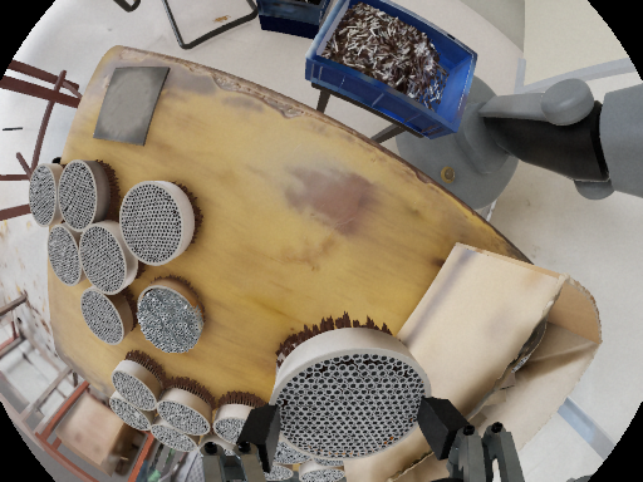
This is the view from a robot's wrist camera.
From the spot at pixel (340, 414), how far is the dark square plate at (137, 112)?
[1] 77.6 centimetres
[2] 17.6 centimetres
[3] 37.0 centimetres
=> [3]
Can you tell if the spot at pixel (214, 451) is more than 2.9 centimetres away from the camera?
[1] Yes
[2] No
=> [1]
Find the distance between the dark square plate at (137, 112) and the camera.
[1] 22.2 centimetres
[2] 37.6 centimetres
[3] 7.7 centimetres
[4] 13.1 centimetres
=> [1]
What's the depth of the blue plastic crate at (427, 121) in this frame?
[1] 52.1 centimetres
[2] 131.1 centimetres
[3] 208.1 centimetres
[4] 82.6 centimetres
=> [1]
